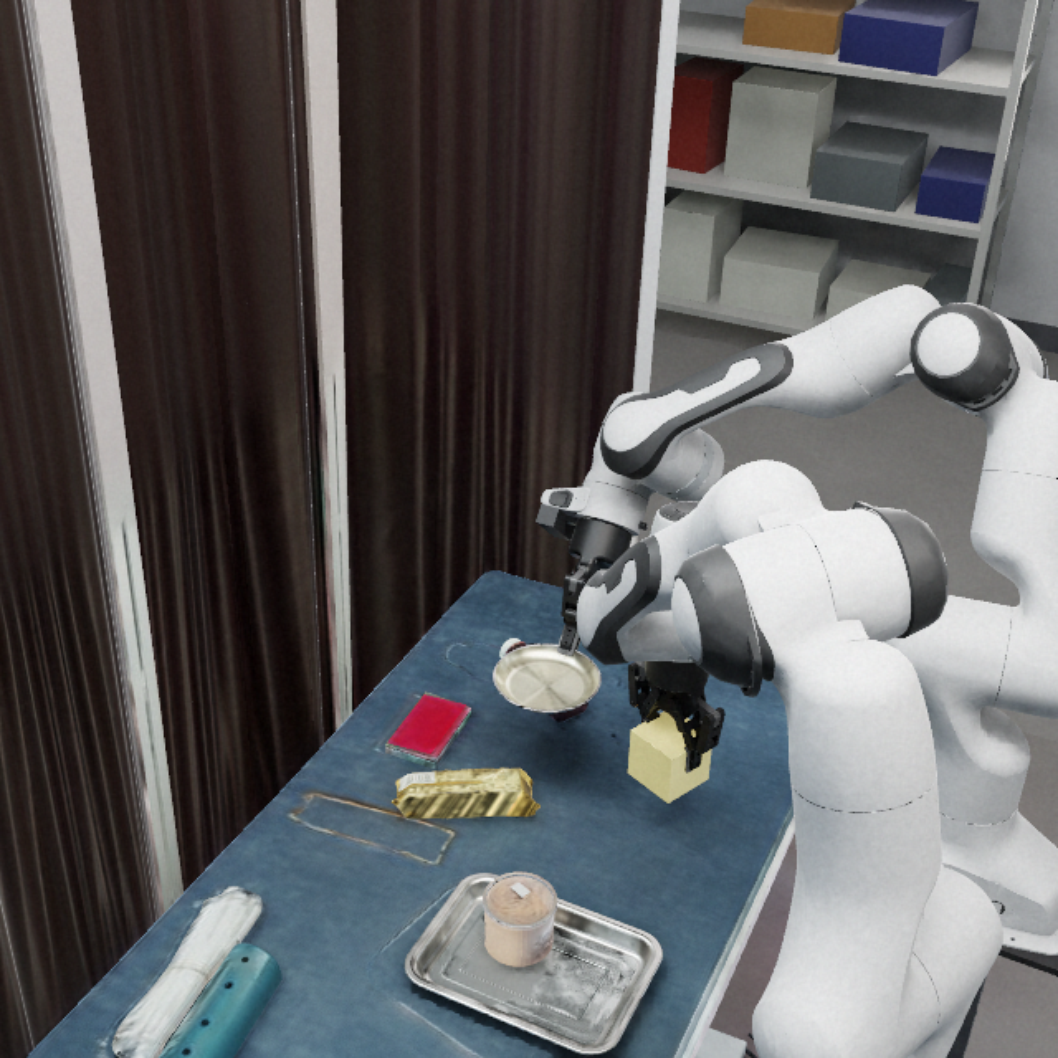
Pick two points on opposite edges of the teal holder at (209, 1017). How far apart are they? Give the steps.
True size ≈ 6.4 cm
Edge pixels: (200, 995), (250, 1029)
Size in the image = sqrt((250 - 200)^2 + (1029 - 995)^2) = 60 px
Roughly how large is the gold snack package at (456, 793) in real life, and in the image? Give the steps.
True size ≈ 16.9 cm
Edge pixels: (396, 795), (532, 791)
Size in the image = sqrt((532 - 396)^2 + (795 - 791)^2) = 136 px
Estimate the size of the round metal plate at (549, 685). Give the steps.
True size ≈ 13.4 cm
Edge pixels: (494, 669), (599, 687)
Size in the image = sqrt((599 - 494)^2 + (687 - 669)^2) = 107 px
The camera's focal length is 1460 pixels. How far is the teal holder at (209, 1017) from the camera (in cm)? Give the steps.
Depth = focal length * true size / size in the image = 1460 * 6.4 / 60 = 155.7 cm
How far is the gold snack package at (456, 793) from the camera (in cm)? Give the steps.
Depth = focal length * true size / size in the image = 1460 * 16.9 / 136 = 181.4 cm
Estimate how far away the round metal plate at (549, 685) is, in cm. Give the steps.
Depth = focal length * true size / size in the image = 1460 * 13.4 / 107 = 182.8 cm
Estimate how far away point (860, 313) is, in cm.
166.8
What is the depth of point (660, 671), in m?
1.658
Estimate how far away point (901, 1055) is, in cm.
112.5
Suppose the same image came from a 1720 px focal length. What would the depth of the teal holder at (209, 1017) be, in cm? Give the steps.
Depth = focal length * true size / size in the image = 1720 * 6.4 / 60 = 183.5 cm
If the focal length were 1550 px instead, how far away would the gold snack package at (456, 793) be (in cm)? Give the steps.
Depth = focal length * true size / size in the image = 1550 * 16.9 / 136 = 192.6 cm
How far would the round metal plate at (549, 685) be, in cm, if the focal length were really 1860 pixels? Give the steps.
Depth = focal length * true size / size in the image = 1860 * 13.4 / 107 = 232.9 cm
